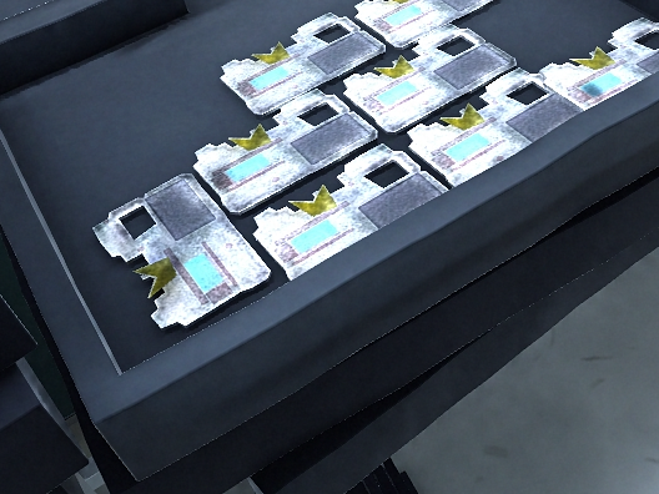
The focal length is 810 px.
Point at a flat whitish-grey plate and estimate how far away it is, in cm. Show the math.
Location: (288, 149)
Endpoints: (210, 187), (349, 112)
Size in the image = sqrt((349 - 210)**2 + (187 - 112)**2) = 158 px
Actual size ~ 6.6 cm
Depth = focal length * actual size / size in the image = 810 * 6.6 / 158 = 33.8 cm
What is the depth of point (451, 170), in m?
0.304
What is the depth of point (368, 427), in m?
0.303
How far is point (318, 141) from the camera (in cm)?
32.3
